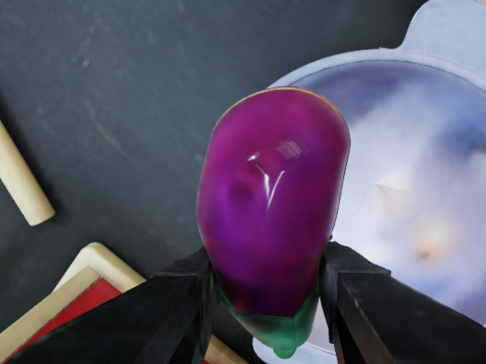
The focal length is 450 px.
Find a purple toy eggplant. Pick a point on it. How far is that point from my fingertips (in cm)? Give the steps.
Where the fingertips would meet: pixel (268, 247), depth ≈ 13.5 cm
Purple toy eggplant: pixel (258, 147), depth ≈ 9.1 cm
Ahead = object depth − fingertip depth = 9.1 − 13.5 = -4.4 cm
Right of the fingertips ≈ -0.1 cm
Down from the fingertips ≈ -2.5 cm
Total distance = √(ahead² + right² + down²) = √((-4.4)² + (-0.1)² + (-2.5)²) = 5.1 cm
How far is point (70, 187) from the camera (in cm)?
24.9
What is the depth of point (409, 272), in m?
0.206
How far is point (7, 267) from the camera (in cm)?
28.1
